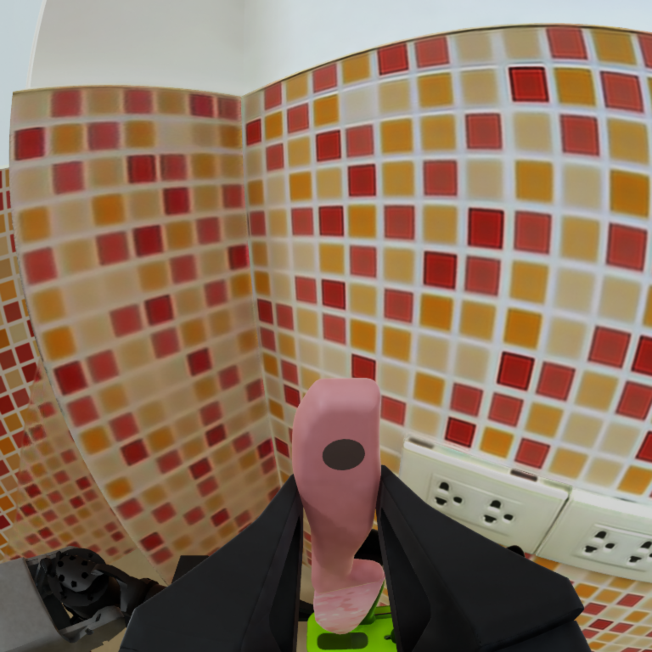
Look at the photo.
Estimate the distance from the camera to the white wall socket at (598, 522). -> 0.129 m
Answer this for the image: the pink knife at (347, 454) closer to the camera than the spot at pixel (609, 561)? -> yes
Does the spot at pixel (495, 483) appear closer to the camera than the spot at pixel (566, 491) in this picture? -> no
distance camera the spot at pixel (509, 488) -> 0.168 m
I want to know how far the spot at pixel (519, 493) is from the camera. -> 0.164 m
